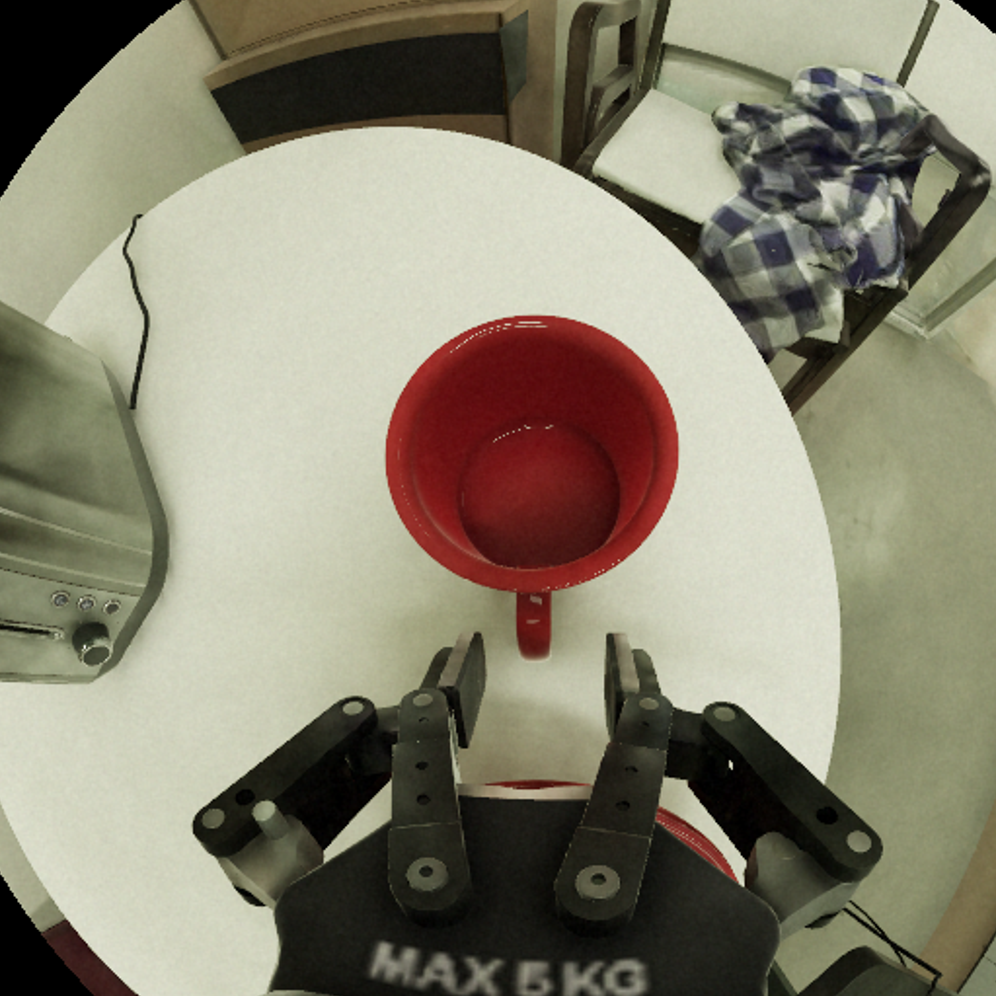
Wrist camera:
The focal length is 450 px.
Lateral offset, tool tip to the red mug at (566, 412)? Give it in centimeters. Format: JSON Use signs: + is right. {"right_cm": 0.8}
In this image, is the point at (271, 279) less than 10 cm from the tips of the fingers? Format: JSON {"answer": false}
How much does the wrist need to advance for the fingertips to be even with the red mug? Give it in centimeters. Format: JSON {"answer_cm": 7.0}
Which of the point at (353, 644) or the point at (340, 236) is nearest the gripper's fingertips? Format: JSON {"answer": "point at (353, 644)"}
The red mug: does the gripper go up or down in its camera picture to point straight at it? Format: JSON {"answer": "up"}
